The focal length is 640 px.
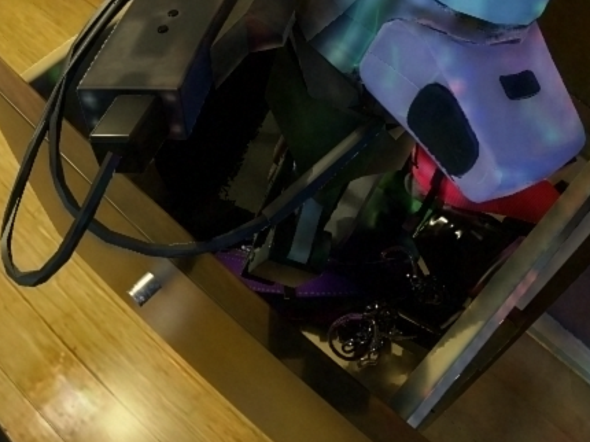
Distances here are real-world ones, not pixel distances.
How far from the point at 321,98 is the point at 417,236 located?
0.735ft

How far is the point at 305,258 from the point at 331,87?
0.080m

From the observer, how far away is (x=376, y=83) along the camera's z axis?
224 millimetres

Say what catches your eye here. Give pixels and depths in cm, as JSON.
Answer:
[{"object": "purple dog collar", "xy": [361, 275], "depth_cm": 42.3}]

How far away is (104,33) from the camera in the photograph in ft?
1.279

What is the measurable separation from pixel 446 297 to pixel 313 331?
0.098 meters

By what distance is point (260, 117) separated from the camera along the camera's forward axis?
0.477 meters

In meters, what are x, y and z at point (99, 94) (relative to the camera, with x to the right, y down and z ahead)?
(-0.064, -0.042, 0.202)

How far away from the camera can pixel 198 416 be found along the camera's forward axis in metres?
1.195

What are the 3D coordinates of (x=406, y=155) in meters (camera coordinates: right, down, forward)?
(0.051, -0.030, 0.292)

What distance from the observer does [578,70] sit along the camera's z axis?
1.065ft

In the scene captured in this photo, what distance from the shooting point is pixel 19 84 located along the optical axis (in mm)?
337

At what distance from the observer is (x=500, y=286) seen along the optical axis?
30.6cm

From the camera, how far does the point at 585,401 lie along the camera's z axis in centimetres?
121.5
